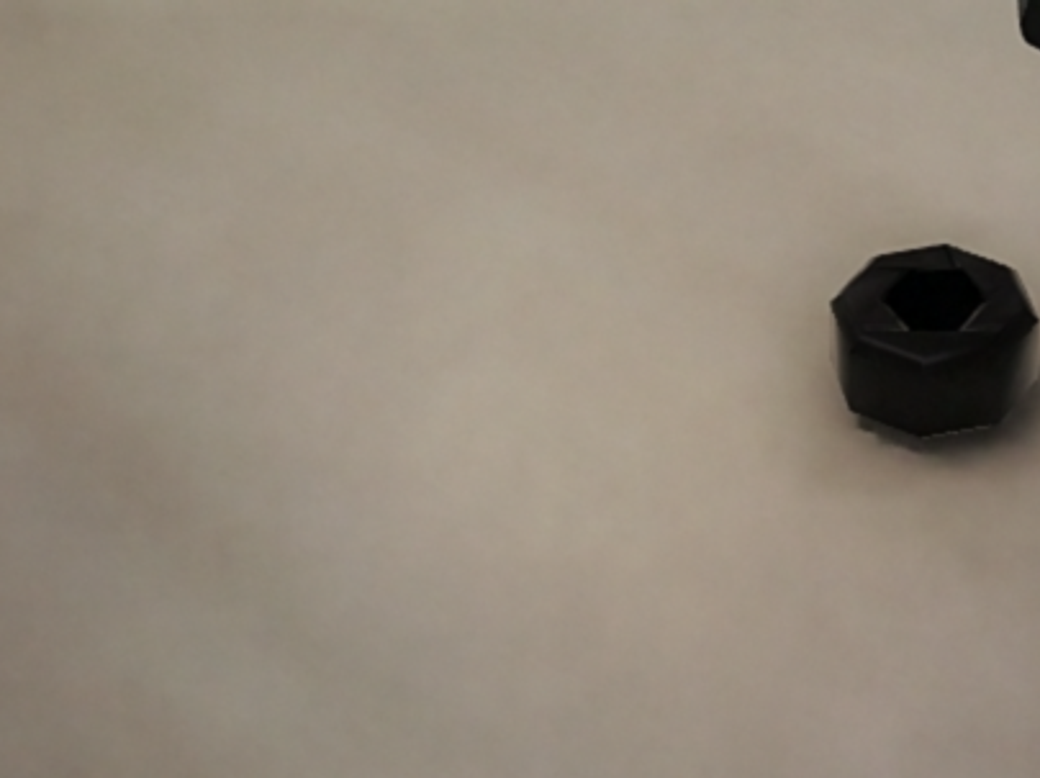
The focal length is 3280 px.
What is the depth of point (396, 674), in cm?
28.2
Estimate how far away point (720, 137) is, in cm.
33.7
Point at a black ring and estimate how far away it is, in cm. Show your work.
Location: (907, 314)
Edges: (829, 358), (1039, 323)
Size in pixels = √((1039 - 829)² + (358 - 323)²) = 213 px
Physical size ≈ 2.0 cm
Depth = focal length × physical size / size in pixels = 3280 × 2.0 / 213 = 30.8 cm
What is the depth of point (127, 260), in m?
0.326
